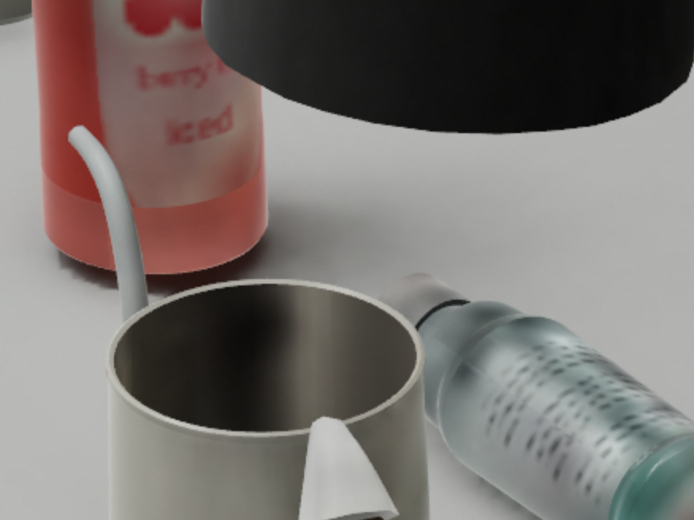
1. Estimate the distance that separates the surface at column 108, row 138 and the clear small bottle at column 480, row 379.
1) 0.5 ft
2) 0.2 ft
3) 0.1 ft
1
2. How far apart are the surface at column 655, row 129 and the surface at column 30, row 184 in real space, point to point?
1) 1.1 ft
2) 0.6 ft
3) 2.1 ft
2
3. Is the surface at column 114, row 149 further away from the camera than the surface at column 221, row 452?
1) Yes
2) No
1
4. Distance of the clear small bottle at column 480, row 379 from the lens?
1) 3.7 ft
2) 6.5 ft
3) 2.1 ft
1
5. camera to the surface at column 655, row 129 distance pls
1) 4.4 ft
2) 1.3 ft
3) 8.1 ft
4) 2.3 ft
1
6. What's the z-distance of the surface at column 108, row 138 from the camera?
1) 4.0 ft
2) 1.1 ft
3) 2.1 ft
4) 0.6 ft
1
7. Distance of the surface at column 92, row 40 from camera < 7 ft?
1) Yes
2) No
1
